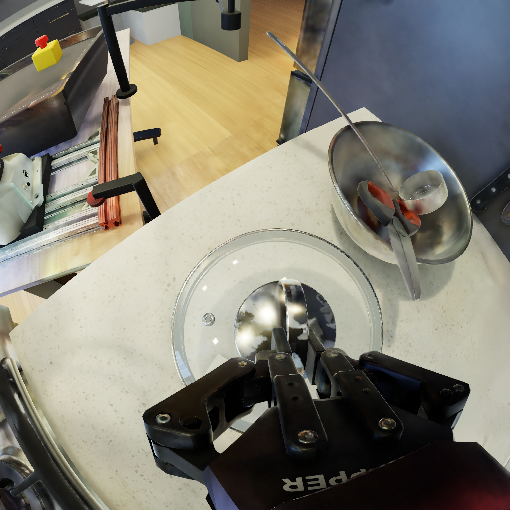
### The kitchen shears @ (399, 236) or the kitchen knife @ (478, 202): which one is nearer the fingertips?
The kitchen shears

### What side-to-side motion aligns the claw with the round utensil @ (425, 190)?
Right: 8.5 inches

### In gripper-forward terms, how far away is the round utensil @ (425, 190) from the tips?
Around 5.6 inches

### From the camera's perspective on the wrist, up or down to point at the round utensil @ (425, 190)?
Up

